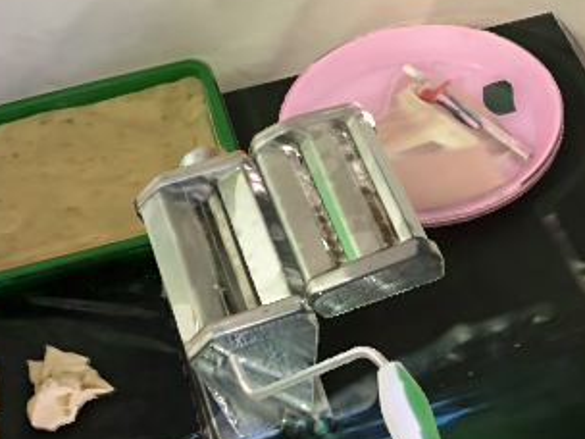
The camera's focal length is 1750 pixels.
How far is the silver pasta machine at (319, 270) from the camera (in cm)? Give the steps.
Actual span ≈ 20.4 cm
Endpoints: (169, 316), (428, 238)
Span in the image = √((428 - 169)² + (316 - 238)²) = 270 px
Depth = focal length × actual span / span in the image = 1750 × 20.4 / 270 = 132.2 cm
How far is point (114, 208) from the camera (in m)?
1.535
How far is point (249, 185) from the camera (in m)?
1.393
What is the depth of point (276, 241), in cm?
134.7
